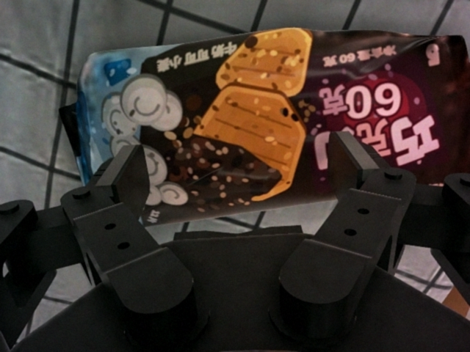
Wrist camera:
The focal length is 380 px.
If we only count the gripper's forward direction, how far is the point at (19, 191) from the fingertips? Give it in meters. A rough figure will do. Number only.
0.04
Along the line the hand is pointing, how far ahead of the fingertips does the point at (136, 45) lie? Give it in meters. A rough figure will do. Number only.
0.04
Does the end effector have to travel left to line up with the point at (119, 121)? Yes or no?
yes
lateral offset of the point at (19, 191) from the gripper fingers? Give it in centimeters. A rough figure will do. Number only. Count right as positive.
-12
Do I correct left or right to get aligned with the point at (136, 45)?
left
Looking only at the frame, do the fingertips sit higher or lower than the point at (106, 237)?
higher
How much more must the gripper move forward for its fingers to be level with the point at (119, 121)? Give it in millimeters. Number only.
9
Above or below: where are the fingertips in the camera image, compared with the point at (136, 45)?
below
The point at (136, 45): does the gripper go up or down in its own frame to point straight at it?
up
